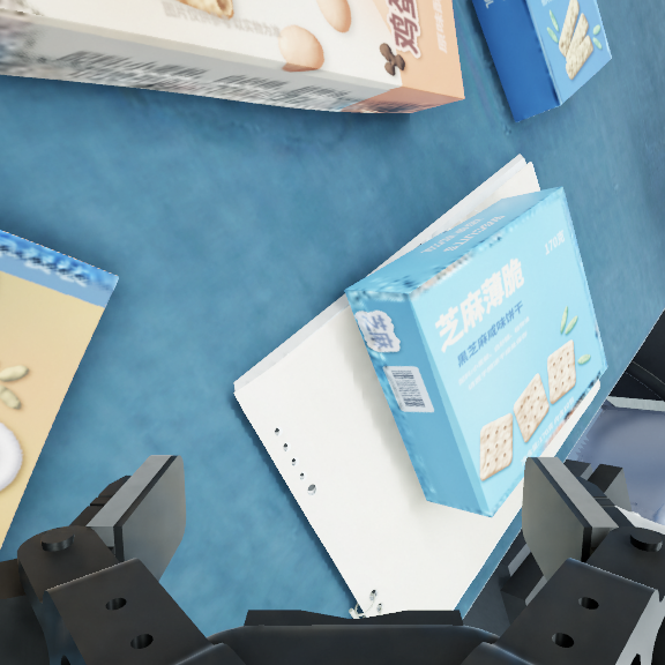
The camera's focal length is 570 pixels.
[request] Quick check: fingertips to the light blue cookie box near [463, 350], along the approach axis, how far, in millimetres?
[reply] 151mm more.
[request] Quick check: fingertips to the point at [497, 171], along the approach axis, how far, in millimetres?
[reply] 283mm more.
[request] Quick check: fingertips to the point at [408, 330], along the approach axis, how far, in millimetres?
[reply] 139mm more.
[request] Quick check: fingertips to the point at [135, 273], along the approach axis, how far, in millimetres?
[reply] 101mm more.
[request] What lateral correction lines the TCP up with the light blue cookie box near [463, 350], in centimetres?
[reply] Looks like 5.6cm right.
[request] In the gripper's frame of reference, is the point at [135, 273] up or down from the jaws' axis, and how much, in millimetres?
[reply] Shift 47mm up.
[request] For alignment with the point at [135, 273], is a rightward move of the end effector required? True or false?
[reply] false
